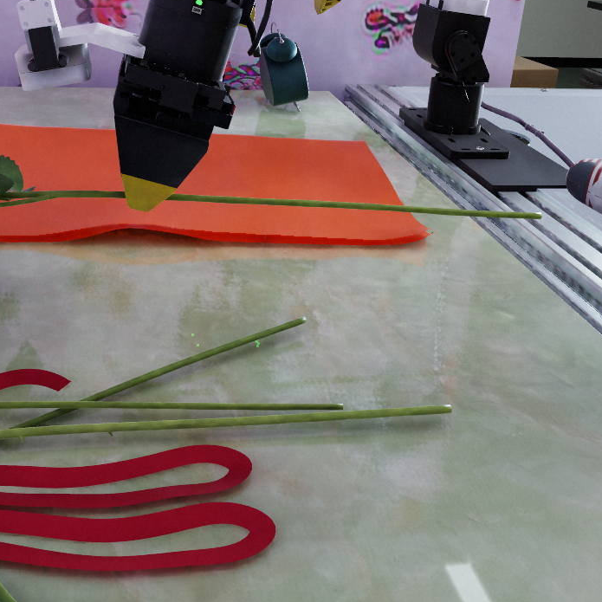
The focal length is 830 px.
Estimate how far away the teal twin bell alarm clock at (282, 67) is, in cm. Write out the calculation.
Real span ≈ 9.7 cm
Edge pixels: (278, 29), (286, 103)
Span in the image = √((286 - 278)² + (103 - 29)²) = 74 px
Depth = focal length · real span / span in the image = 830 · 9.7 / 74 = 108.8 cm
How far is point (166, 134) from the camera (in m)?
0.509
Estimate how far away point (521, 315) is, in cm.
59.0
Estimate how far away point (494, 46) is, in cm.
132.3
